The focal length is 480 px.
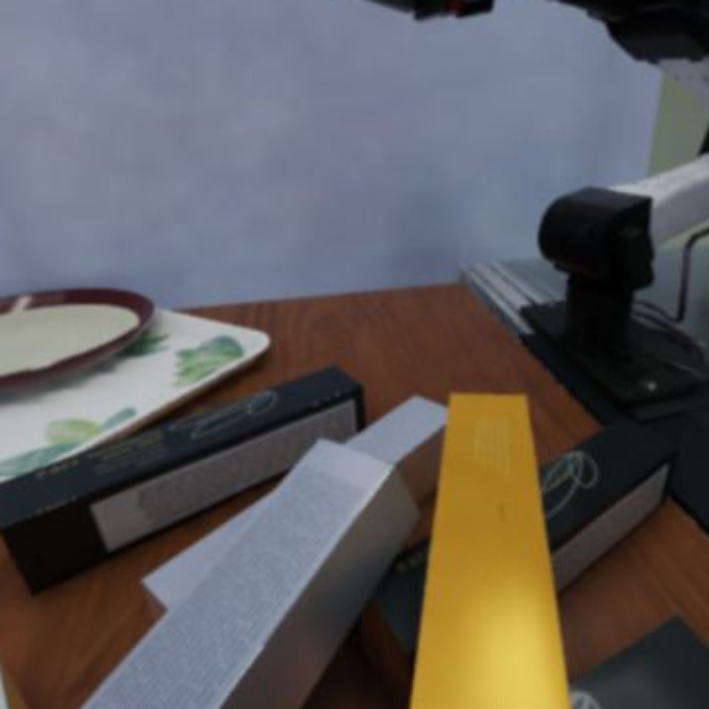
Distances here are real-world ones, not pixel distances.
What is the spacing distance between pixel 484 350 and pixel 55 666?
1.132 ft

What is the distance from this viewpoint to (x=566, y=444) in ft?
1.04

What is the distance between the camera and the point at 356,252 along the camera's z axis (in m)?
0.67

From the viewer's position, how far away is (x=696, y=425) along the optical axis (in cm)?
30.4

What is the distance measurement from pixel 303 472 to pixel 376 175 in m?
0.50

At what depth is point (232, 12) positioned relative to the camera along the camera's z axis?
21.11 inches

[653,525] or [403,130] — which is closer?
[653,525]

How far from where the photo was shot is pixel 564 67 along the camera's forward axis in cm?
56.1

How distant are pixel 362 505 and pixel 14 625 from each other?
185mm

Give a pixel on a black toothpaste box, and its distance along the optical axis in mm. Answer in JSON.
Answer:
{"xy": [193, 464], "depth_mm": 304}

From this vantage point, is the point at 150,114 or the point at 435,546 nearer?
the point at 435,546

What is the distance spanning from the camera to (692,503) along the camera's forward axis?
24.7 centimetres

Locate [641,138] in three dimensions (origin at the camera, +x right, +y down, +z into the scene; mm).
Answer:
(442, -333, 606)

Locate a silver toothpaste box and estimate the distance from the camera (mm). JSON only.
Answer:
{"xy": [232, 678], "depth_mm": 162}

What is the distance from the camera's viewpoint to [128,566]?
11.72 inches

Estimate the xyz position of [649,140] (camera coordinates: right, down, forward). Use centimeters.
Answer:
(45.8, -33.3, 60.8)

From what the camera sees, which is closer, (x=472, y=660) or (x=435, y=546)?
(x=472, y=660)

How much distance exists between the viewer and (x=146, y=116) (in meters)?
0.58

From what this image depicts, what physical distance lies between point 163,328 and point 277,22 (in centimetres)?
35.0
